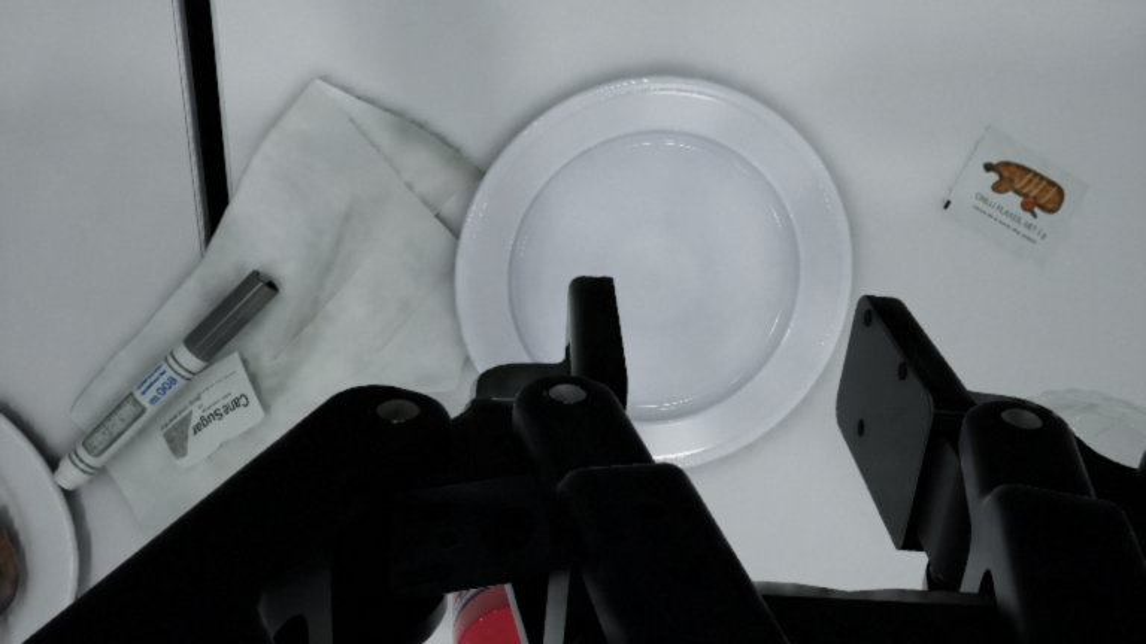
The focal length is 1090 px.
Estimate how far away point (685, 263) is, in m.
0.525
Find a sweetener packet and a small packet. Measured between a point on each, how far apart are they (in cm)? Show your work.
Sweetener packet: at (208, 418), depth ≈ 50.6 cm
Small packet: at (1028, 200), depth ≈ 53.8 cm
Difference in the image plane ≈ 40.7 cm
Depth difference = 53.8 - 50.6 = 3.2 cm
Total distance = sqrt(difference in the image plane^2 + depth difference^2) = sqrt(40.7^2 + 3.2^2) = 40.8 cm
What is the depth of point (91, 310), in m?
0.498
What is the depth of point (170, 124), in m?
0.485
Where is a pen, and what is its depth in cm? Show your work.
Position in the image: (124, 419)
Edge pixels: (60, 485), (191, 354)
Apparent size = sqrt((191 - 60)^2 + (485 - 354)^2) = 185 px
Actual size ≈ 8.7 cm
Distance from the camera = focal length * actual size / apparent size = 1090 * 8.7 / 185 = 51.3 cm
